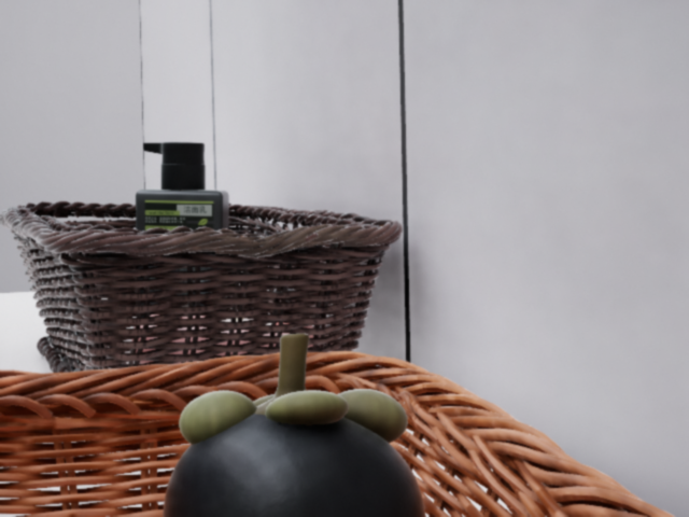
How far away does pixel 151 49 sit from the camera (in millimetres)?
1229

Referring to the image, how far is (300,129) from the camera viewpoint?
2.355 feet

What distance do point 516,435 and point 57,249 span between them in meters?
0.285

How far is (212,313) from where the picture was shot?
1.628 feet

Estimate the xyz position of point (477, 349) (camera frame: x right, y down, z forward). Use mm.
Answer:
(70, 48, 511)

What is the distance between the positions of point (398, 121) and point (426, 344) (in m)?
0.130

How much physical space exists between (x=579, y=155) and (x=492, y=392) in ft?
0.459

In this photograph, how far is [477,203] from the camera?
1.640ft

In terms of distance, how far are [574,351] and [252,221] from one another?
357mm

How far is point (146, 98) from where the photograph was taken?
127.4 centimetres

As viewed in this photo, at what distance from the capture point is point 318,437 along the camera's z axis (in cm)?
21.8

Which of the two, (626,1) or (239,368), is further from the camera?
(626,1)

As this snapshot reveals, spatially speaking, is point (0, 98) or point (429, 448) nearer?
point (429, 448)

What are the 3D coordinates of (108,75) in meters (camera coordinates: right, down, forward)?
(-0.321, -0.248, 1.322)

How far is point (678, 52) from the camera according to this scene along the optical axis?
1.209 ft

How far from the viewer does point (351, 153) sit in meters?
0.634

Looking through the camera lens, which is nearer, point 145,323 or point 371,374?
point 371,374
